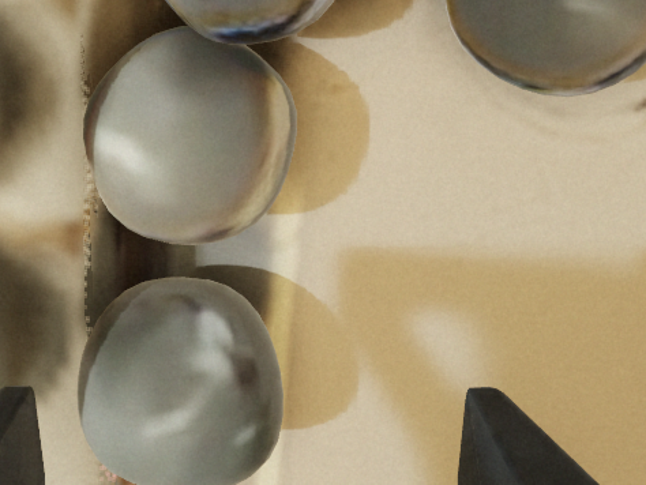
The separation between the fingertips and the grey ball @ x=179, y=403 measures 4.0 cm.
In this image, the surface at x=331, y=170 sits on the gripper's right.
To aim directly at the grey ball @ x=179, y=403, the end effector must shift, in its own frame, down.
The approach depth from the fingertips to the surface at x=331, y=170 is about 5.9 cm.
